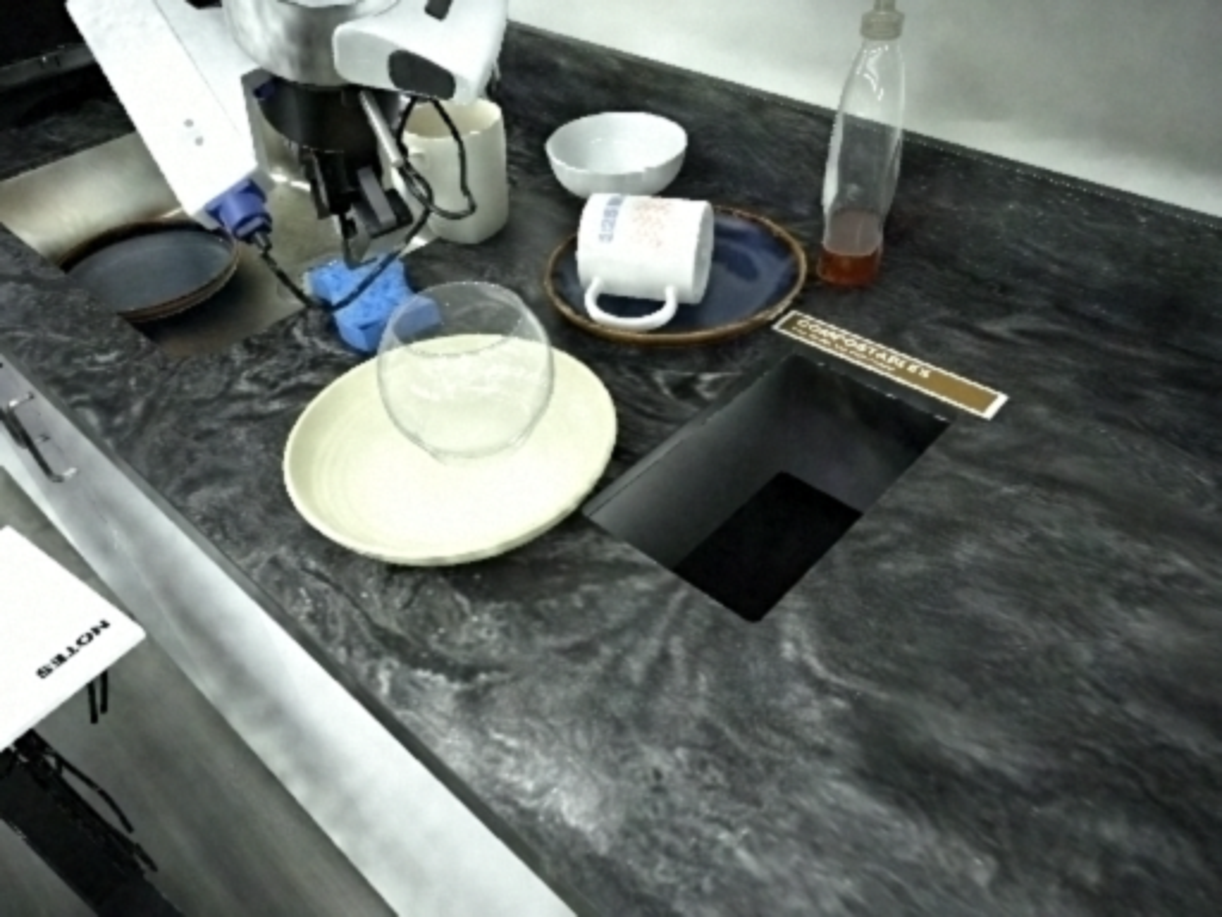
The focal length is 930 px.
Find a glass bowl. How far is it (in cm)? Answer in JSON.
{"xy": [459, 371], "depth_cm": 58.3}
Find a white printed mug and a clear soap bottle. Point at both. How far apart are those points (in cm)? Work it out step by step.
White printed mug: pixel (674, 242), depth ≈ 72.4 cm
Clear soap bottle: pixel (872, 192), depth ≈ 73.5 cm
Difference across the image ≈ 16.2 cm
Depth difference = 73.5 − 72.4 = 1.1 cm
Distance = √(difference across the image² + depth difference²) = √(16.2² + 1.1²) = 16.2 cm
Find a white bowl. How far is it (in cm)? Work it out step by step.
Position in the image: (640, 154)
Opposite edges: (549, 159), (684, 149)
Size in pixels = √((684 − 549)² + (159 − 149)²) = 135 px
True size ≈ 14.0 cm
Depth = focal length × true size / size in pixels = 930 × 14.0 / 135 = 96.4 cm
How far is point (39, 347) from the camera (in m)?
0.806
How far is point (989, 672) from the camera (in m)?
0.520
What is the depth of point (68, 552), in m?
1.819
